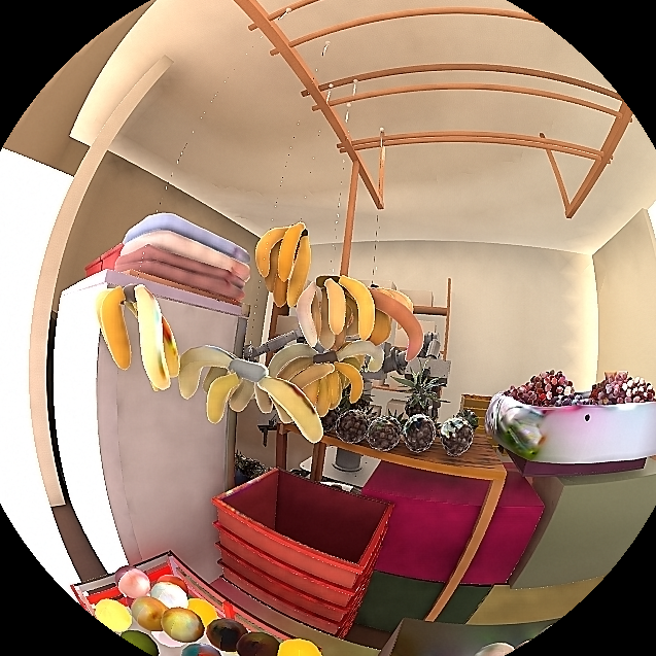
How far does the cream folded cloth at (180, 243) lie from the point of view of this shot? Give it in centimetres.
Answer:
about 40.3 cm
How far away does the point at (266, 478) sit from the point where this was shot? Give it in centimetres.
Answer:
about 62.0 cm
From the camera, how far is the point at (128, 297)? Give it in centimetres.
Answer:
about 22.9 cm
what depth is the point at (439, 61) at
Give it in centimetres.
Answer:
about 80.2 cm
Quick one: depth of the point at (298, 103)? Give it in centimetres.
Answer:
about 134.1 cm
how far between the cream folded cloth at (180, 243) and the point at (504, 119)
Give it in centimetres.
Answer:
about 209.4 cm
